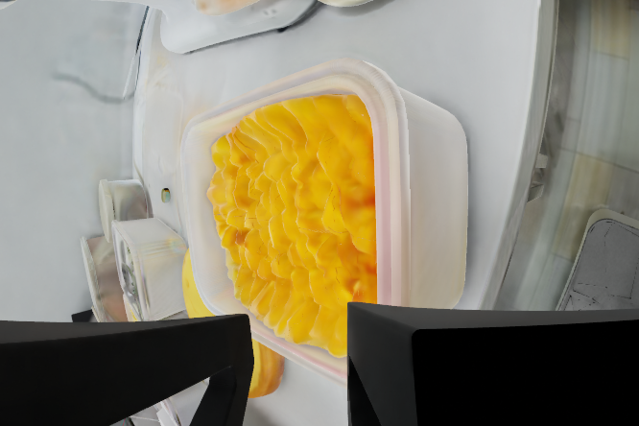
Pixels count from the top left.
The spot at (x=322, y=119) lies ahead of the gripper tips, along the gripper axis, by 9.4 cm.
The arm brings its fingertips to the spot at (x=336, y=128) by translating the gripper 0.8 cm right, 5.8 cm up and 9.1 cm forward.
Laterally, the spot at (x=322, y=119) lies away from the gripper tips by 0.1 cm right.
